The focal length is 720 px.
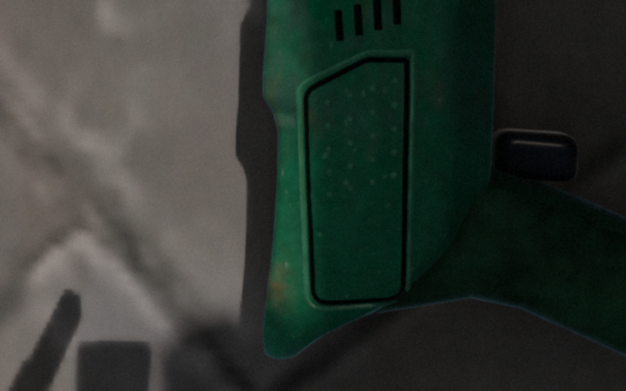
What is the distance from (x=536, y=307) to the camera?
0.223 meters

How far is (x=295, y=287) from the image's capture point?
21.8 cm

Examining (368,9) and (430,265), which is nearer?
(368,9)

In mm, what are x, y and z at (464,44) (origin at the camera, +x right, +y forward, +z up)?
(41, 197, 41)

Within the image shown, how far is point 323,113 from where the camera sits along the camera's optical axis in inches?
7.91

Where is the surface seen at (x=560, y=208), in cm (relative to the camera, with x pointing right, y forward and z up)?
(7.4, 21.7, -0.4)

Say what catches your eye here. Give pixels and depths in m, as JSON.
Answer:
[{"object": "green power drill", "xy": [416, 182], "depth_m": 0.203}]

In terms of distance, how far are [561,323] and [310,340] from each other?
0.079 metres

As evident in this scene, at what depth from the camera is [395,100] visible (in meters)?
0.197

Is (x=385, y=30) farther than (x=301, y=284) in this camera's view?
No

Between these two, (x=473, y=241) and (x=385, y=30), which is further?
(x=473, y=241)

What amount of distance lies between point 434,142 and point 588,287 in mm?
67

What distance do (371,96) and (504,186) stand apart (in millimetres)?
52

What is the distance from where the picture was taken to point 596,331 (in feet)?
0.735

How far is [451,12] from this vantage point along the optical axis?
19.3 centimetres

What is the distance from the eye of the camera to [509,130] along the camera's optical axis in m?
0.223

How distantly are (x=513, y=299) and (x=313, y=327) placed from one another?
0.203ft

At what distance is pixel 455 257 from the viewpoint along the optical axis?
21.5 cm
